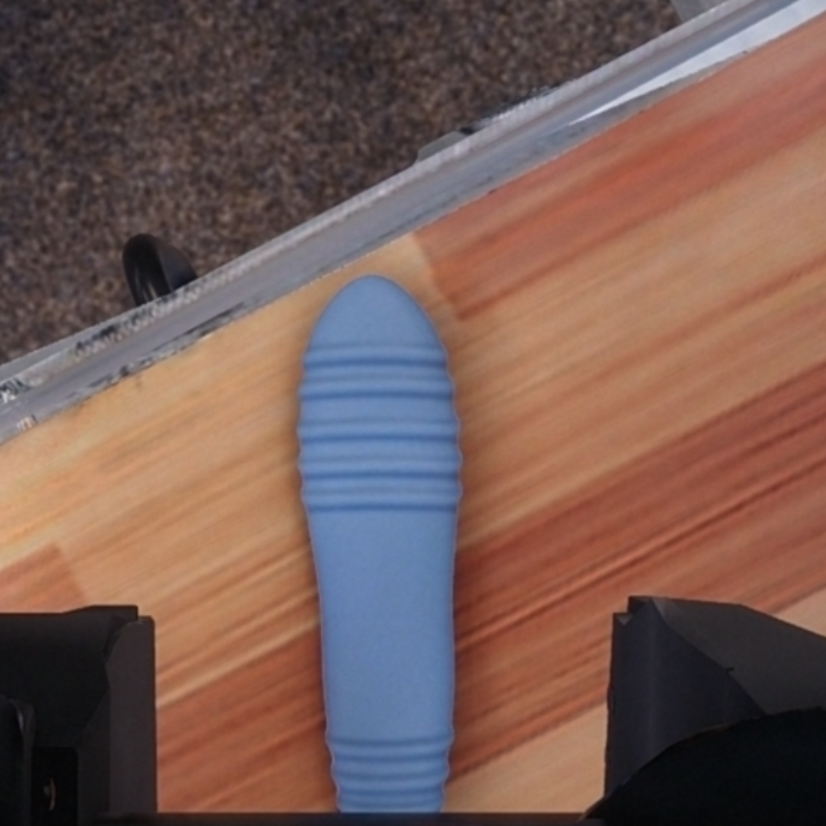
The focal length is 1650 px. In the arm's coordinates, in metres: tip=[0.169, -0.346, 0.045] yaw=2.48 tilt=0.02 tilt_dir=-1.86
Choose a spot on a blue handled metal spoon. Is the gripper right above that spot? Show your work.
Blue handled metal spoon: at (369, 631)
Spot straight below the gripper: (346, 577)
Offset right in the image ≈ 0.003 m
Offset up in the image ≈ -0.008 m
Image right, in the arm's axes = (cos(yaw), sin(yaw)) = (cos(2.48), sin(2.48)) = (-0.789, 0.614)
Image up, in the arm's axes = (-sin(yaw), cos(yaw)) = (-0.614, -0.789)
Move = offset right × image right + offset up × image up = 0.003 × (-0.789, 0.614) + (-0.008) × (-0.614, -0.789) = (0.003, 0.008) m
New position = tip + move = (0.169, -0.346) + (0.003, 0.008) = (0.172, -0.338) m
Length of the move = √(0.003² + 0.008²) = 0.009 m
Lined up (within 0.02 m)? 0.009 < 0.02, so yes
